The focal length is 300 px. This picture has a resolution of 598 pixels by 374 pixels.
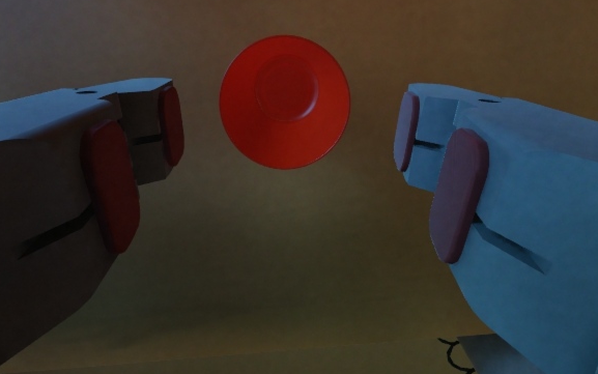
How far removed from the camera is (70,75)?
0.802 ft

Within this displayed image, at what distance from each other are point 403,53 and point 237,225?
0.219 metres

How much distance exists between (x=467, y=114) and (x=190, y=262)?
0.319 metres

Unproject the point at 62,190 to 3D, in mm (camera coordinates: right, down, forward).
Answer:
(-43, 1, 53)

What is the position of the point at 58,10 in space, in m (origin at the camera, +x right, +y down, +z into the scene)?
(-0.186, -0.136, 0.225)

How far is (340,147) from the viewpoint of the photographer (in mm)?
278

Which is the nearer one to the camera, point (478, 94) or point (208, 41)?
point (478, 94)

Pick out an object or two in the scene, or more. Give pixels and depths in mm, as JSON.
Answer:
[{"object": "red plastic cup", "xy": [274, 96], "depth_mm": 256}]

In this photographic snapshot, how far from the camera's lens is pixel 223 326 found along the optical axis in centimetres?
37.3

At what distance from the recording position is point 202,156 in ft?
0.913

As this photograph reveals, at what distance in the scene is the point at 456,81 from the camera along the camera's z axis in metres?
0.257

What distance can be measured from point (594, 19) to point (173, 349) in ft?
1.780

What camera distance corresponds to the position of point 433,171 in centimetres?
11.3

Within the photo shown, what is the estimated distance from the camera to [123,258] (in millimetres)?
325

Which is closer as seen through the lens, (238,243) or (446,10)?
(446,10)

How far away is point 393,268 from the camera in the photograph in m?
0.340

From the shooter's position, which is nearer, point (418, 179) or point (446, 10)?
point (418, 179)

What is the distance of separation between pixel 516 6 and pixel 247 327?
414 millimetres
